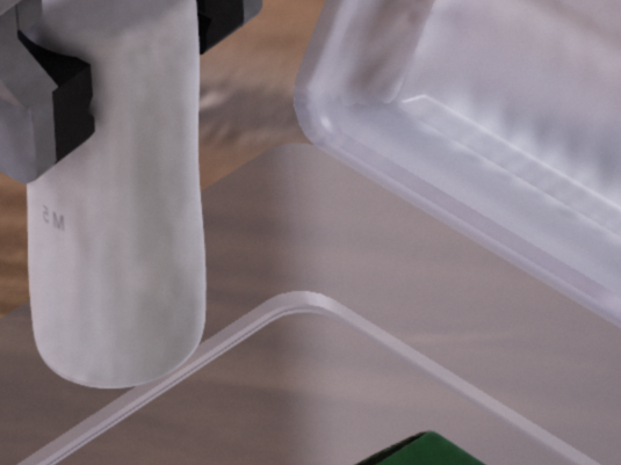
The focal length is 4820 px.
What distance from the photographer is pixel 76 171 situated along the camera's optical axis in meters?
0.796

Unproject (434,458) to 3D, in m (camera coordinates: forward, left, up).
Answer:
(0.842, -0.022, -0.040)

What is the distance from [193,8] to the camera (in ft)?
2.590

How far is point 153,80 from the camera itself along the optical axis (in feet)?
2.580

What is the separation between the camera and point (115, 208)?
0.802 meters

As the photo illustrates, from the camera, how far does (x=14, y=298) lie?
3.287 ft

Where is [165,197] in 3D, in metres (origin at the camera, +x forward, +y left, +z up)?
(0.805, 0.024, 0.006)

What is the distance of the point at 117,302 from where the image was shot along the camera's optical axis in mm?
815

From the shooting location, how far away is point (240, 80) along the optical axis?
3.479ft

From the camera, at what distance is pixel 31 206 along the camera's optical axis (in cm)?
81.2

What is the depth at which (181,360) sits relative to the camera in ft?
2.730

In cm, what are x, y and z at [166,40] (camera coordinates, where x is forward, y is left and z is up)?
(78.4, 2.3, 3.1)
